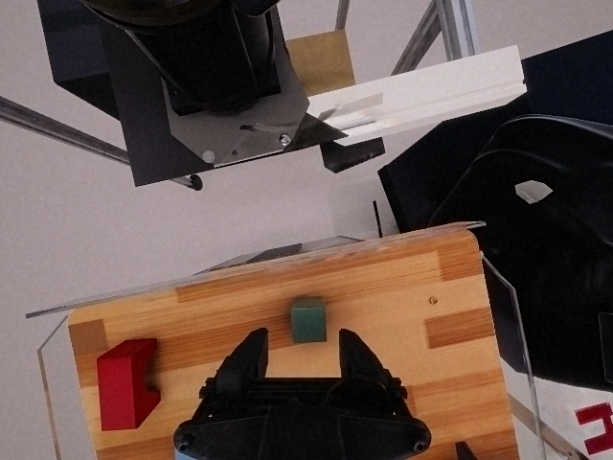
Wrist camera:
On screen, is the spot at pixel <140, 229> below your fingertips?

No.

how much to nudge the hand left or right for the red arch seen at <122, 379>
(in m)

Left 0.147 m.

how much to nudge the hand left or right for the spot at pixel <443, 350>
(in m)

Right 0.133 m.

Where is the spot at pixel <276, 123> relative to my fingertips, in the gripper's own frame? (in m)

Left 0.023 m / up 0.166 m / forward 0.035 m.

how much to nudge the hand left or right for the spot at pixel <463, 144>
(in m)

Right 0.267 m.

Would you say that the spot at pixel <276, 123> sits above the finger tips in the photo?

Yes.

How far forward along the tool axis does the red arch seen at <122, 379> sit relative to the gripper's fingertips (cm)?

~2.1 cm.

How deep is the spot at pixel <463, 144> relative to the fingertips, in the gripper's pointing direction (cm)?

~22.6 cm.

